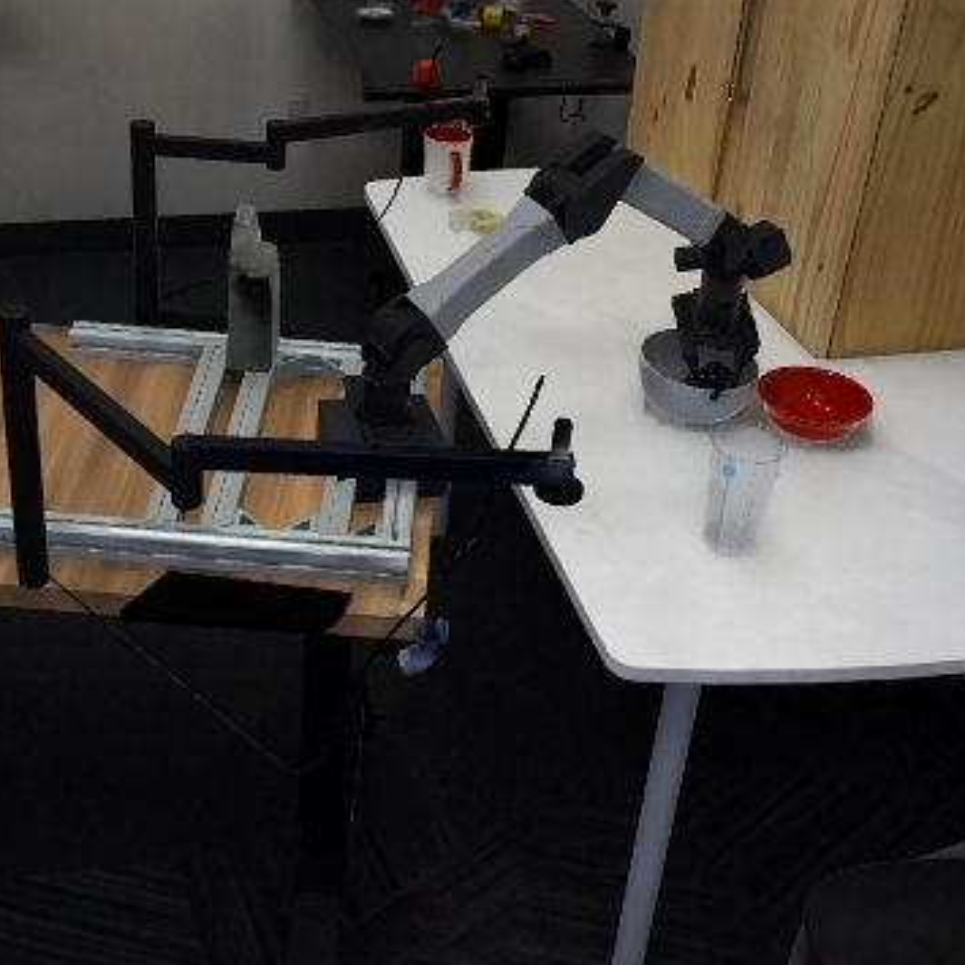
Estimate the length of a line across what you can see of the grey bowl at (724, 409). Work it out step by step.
Real span ≈ 14.7 cm
Edges: (642, 388), (747, 403)
Span in pixels = √((747 - 642)² + (403 - 388)²) = 106 px
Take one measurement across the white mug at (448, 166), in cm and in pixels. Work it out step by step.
Real span ≈ 14.0 cm
Edges: (448, 125), (448, 198)
Span in pixels = 198 - 125 = 73 px
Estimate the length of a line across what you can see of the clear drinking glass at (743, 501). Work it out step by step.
Real span ≈ 16.1 cm
Edges: (739, 554), (750, 424)
Span in pixels = √((750 - 739)² + (554 - 424)²) = 130 px
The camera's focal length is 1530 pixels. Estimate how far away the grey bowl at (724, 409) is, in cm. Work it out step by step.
Distance = focal length · real span / span in pixels = 1530 · 14.7 / 106 = 212.2 cm
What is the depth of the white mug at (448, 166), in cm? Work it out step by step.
Distance = focal length · real span / span in pixels = 1530 · 14.0 / 73 = 293.4 cm
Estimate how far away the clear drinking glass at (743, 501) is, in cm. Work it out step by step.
Distance = focal length · real span / span in pixels = 1530 · 16.1 / 130 = 189.5 cm
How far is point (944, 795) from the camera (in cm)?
258.4
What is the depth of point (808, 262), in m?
2.348
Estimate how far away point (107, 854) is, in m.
2.362
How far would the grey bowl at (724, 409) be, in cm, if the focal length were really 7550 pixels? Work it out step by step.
Distance = focal length · real span / span in pixels = 7550 · 14.7 / 106 = 1047.0 cm
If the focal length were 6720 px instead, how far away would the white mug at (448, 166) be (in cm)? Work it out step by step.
Distance = focal length · real span / span in pixels = 6720 · 14.0 / 73 = 1288.8 cm
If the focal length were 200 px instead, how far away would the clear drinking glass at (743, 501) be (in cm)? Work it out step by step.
Distance = focal length · real span / span in pixels = 200 · 16.1 / 130 = 24.8 cm
